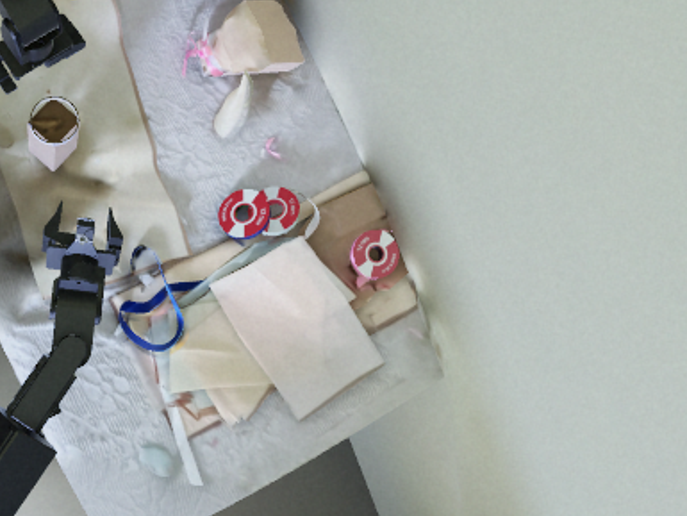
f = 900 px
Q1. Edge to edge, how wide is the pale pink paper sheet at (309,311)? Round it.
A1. About 22cm

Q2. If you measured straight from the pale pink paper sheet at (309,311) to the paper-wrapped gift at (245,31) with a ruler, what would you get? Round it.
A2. About 52cm

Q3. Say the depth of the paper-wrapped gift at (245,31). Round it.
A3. About 161cm

